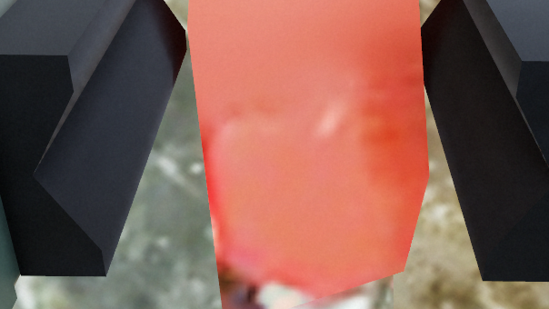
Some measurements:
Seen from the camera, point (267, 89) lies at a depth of 93 millimeters.
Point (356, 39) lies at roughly 93 millimeters from the camera.
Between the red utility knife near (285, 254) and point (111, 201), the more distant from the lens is the red utility knife near (285, 254).
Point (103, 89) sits 76 millimeters from the camera.
